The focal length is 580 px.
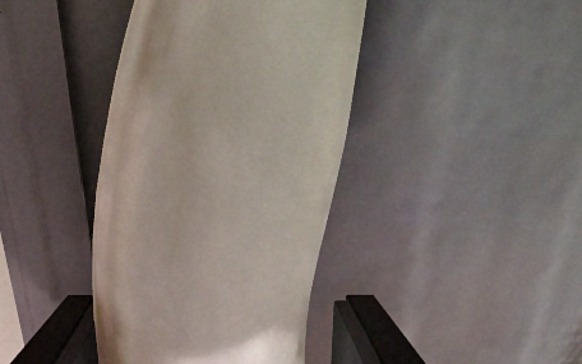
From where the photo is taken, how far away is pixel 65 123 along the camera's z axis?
0.449ft

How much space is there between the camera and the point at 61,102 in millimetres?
135

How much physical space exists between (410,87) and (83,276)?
0.329 ft

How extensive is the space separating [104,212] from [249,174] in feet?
0.096

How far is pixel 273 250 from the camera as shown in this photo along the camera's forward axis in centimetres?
10.4

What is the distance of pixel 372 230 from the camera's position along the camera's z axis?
0.172 metres

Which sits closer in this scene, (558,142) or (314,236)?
(314,236)

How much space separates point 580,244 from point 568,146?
0.035m

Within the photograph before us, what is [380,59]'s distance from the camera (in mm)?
152

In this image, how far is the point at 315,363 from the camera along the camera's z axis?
18.9 cm

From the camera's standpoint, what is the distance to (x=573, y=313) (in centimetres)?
20.3

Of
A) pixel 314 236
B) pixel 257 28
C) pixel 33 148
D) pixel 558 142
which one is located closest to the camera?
pixel 257 28

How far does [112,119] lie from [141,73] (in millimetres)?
12

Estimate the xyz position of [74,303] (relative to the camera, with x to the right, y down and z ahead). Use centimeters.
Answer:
(-4.9, 2.7, 12.6)

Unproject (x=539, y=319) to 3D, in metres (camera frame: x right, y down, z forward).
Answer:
(0.082, 0.046, 0.201)

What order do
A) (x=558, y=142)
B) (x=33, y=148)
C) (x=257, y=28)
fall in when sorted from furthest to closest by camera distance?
(x=558, y=142) > (x=33, y=148) > (x=257, y=28)

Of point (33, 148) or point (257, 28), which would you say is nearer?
point (257, 28)

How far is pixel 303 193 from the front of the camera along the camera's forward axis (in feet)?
0.336

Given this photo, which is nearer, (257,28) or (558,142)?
(257,28)

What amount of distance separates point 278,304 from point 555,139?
10.3 cm

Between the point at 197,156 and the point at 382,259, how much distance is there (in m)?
0.100

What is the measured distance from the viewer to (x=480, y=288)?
0.190 metres

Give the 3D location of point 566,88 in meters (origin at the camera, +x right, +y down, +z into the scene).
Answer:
(0.073, -0.024, 0.167)
